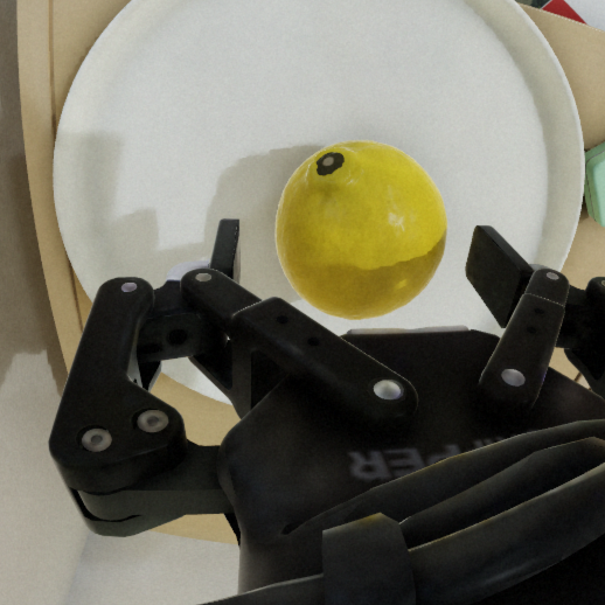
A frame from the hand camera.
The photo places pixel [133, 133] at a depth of 7 in.
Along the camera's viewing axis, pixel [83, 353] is 3 in out.
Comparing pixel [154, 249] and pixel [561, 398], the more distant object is pixel [154, 249].
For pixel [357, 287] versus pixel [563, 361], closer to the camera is pixel [357, 287].
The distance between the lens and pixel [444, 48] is 6 in.
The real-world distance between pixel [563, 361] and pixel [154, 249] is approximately 11 in.
